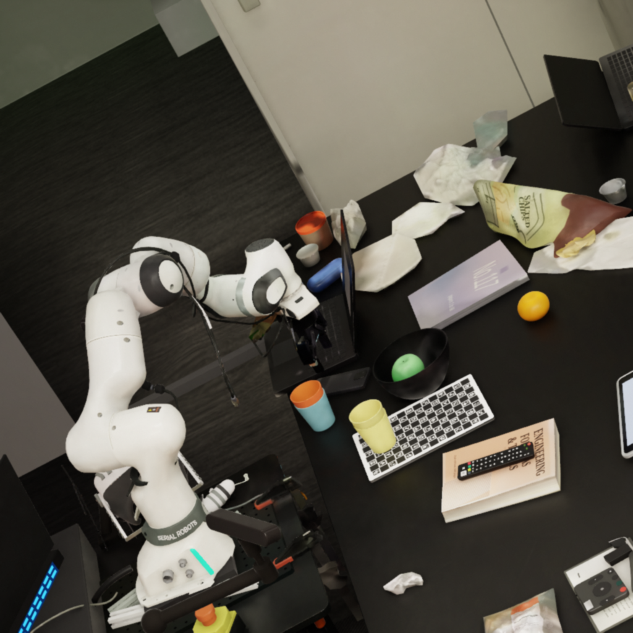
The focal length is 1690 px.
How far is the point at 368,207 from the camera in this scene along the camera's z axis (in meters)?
4.69

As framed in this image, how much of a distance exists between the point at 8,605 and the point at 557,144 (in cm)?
195.9

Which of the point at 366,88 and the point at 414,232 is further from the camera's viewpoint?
the point at 366,88

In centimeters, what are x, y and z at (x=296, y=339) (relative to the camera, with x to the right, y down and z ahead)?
(-5.1, 5.7, 423.9)

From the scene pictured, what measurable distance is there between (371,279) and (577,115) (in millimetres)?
673

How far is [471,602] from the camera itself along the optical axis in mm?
3158

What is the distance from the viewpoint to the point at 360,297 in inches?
169.28

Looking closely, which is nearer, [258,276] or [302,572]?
[302,572]

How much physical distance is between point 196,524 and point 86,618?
29.3 cm

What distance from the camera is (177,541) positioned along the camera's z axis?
335.0 centimetres

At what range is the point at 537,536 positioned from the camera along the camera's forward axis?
127.00 inches

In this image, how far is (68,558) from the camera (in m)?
3.58

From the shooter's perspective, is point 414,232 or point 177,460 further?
point 414,232

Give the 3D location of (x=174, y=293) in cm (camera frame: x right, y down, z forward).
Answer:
(-28.5, -4.6, 337.6)

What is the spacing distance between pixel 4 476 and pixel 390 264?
131.7cm

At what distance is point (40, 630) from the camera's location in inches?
134.30

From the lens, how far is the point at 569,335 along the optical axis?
3.73m
